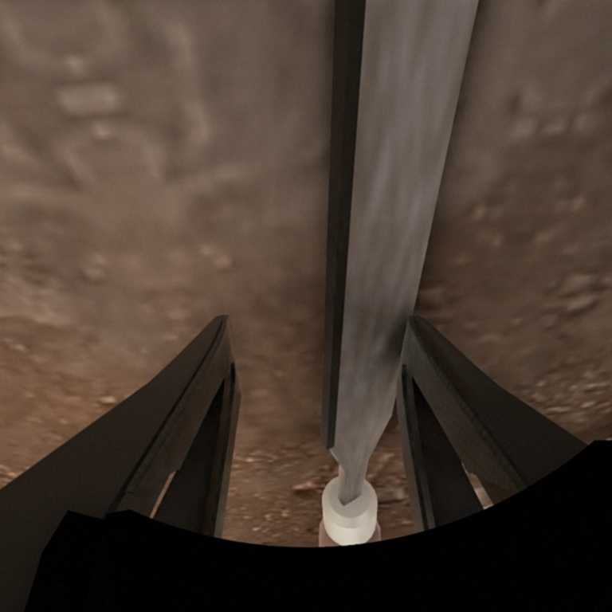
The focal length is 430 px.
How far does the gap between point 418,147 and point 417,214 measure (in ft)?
0.048

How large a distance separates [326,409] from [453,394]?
0.157 ft

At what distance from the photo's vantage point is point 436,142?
0.258ft

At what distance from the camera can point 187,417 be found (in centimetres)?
7.2

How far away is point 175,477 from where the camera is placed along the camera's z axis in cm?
9.4

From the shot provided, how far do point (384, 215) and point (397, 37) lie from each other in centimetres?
3.0

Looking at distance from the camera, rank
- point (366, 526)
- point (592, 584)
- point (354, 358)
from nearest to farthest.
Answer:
point (592, 584) → point (354, 358) → point (366, 526)

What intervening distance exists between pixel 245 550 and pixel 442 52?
2.98 inches

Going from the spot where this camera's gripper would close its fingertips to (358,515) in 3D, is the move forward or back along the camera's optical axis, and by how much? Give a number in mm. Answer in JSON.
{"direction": "forward", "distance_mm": 45}

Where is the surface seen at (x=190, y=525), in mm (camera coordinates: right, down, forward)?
(-24, 46, 90)

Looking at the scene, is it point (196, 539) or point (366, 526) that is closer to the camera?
point (196, 539)

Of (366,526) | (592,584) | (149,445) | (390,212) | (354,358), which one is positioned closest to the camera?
(592,584)

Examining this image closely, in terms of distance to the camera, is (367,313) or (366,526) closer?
(367,313)

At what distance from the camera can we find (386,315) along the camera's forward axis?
4.03 inches

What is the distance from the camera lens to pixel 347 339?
0.328 ft

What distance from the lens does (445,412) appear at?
7.7 cm

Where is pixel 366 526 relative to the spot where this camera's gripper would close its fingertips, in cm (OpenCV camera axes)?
(2.0, 7.3, 4.6)

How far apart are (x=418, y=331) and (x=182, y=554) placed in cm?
9.0

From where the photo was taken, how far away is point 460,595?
0.052 feet

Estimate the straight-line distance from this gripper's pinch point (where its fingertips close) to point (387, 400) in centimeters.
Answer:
3.4

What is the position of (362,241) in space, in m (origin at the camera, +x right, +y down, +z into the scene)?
(0.011, -0.013, 0.084)

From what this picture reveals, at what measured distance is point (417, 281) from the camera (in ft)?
0.331

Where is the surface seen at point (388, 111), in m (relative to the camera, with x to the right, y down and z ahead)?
(0.013, -0.031, 0.069)

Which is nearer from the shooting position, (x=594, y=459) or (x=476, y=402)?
(x=594, y=459)

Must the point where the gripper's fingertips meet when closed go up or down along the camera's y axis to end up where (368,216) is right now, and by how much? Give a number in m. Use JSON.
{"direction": "up", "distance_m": 0.025}

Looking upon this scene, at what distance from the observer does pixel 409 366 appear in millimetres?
99
